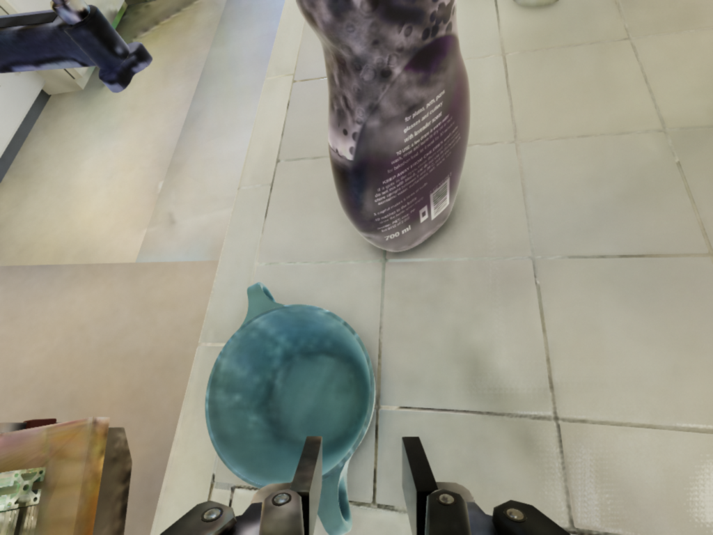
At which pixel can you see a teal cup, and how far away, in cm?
(294, 371), 25.6 cm

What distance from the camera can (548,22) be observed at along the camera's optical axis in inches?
14.15

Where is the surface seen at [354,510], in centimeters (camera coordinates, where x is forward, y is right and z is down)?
(21.8, -0.2, 15.2)

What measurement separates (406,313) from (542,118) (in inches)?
8.57

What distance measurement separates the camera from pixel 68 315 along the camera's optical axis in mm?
1474

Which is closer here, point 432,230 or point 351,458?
point 351,458

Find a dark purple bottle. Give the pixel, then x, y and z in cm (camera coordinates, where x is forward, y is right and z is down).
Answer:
[414, 42], at (13.5, 2.3, -8.7)

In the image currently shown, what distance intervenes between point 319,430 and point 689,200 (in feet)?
1.036

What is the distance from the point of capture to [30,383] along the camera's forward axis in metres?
1.374

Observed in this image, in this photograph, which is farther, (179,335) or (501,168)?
(179,335)

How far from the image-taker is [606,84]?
314 millimetres

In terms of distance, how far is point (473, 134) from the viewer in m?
0.320

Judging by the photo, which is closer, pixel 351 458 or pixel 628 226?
pixel 351 458

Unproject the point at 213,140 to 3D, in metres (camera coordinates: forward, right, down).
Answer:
(1.750, -0.720, -0.639)

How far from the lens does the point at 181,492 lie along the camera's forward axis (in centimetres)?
24.2

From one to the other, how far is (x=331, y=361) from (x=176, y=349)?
127.1 cm

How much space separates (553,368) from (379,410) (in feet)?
0.389

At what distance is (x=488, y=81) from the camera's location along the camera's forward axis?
34.2 cm

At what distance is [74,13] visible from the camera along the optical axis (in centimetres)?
19.7
